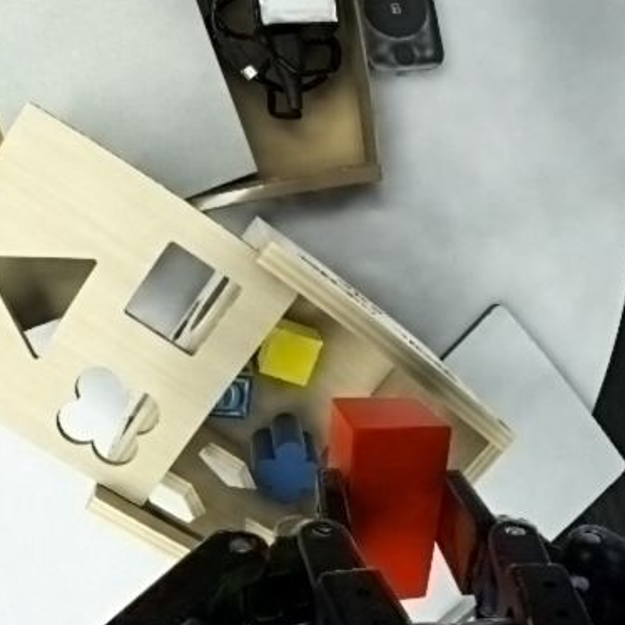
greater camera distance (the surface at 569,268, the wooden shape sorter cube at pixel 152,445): surface at 569,268
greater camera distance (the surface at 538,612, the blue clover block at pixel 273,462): blue clover block at pixel 273,462
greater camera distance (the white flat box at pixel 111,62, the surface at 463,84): surface at 463,84
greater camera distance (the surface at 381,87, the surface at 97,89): surface at 381,87
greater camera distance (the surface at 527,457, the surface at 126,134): surface at 527,457
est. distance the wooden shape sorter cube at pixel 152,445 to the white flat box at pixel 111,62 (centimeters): 18.9
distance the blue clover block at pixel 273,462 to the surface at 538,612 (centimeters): 25.9
